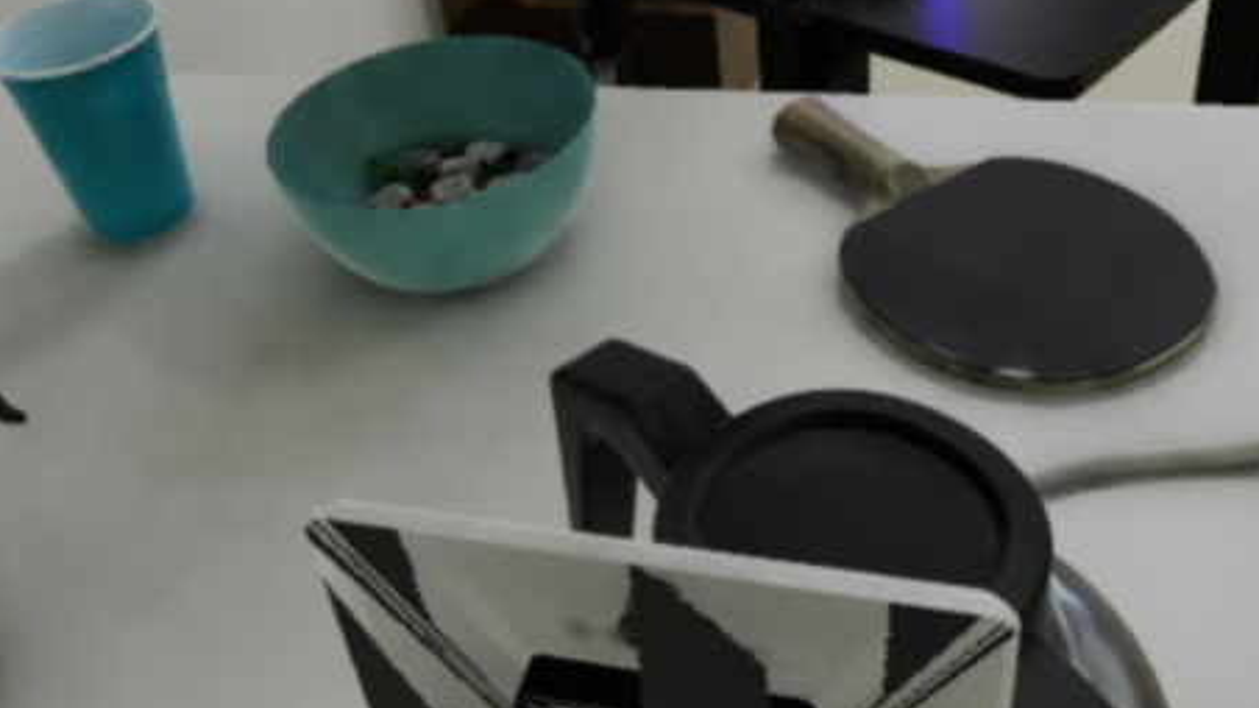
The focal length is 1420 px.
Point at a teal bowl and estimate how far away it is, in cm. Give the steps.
Position in the image: (330, 124)
Edges: (268, 164), (590, 164)
Span in pixels = 590 - 268 = 322 px
Physical span: about 16.6 cm
Depth = focal length * physical span / span in pixels = 1420 * 16.6 / 322 = 73.2 cm
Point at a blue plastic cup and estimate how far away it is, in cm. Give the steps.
Position in the image: (101, 59)
Edges: (48, 0), (185, 217)
Span in pixels = sqrt((185 - 48)^2 + (217 - 0)^2) = 257 px
Physical span: about 13.7 cm
Depth = focal length * physical span / span in pixels = 1420 * 13.7 / 257 = 75.7 cm
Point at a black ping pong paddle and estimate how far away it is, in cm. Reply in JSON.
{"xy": [1006, 299], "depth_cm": 63.7}
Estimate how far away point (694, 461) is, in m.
0.350
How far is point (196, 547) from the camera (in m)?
0.602
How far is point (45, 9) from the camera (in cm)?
77.6
